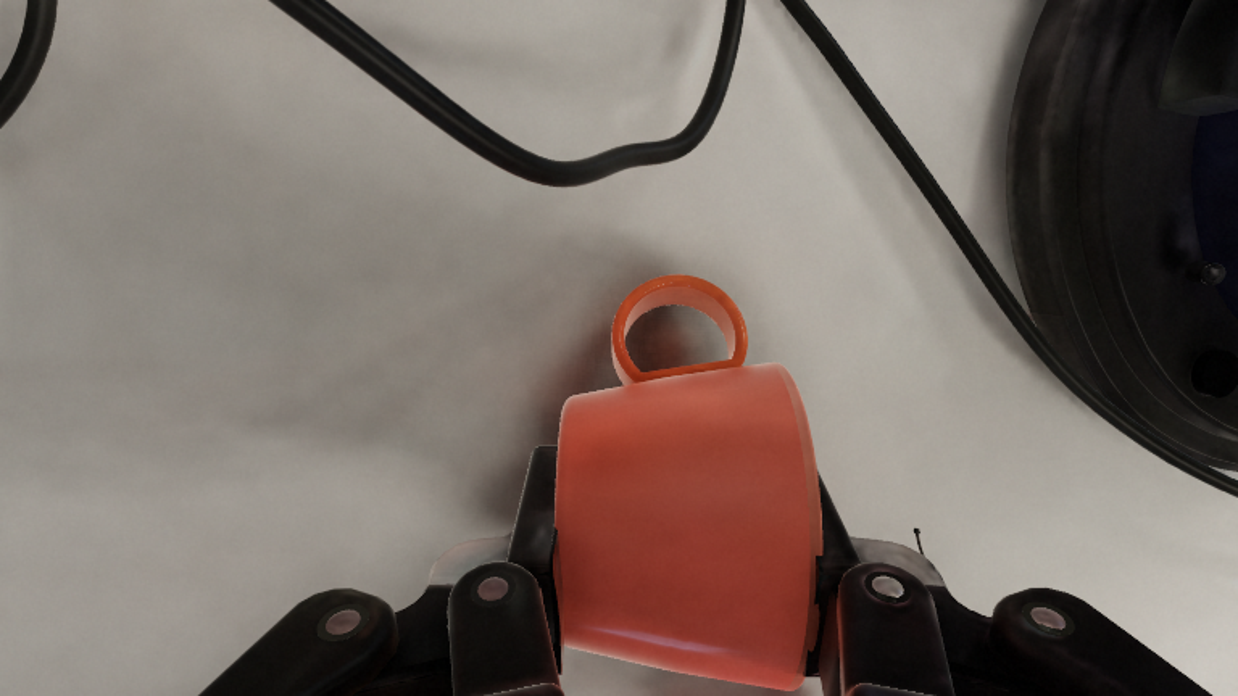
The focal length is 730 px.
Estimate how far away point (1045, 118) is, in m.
0.161
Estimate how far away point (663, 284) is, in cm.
14.5
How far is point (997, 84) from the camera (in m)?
0.170
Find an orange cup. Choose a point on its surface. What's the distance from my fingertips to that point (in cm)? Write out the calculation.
Where the fingertips would meet: pixel (665, 484), depth ~ 14.5 cm
Orange cup: pixel (710, 524), depth ~ 11.0 cm
Ahead = object depth - fingertip depth = 11.0 - 14.5 = -3.5 cm
Right of the fingertips ~ 0.5 cm
Down from the fingertips ~ -0.1 cm
Distance = sqrt(ahead**2 + right**2 + down**2) = sqrt((-3.5)**2 + 0.5**2 + (-0.1)**2) = 3.5 cm
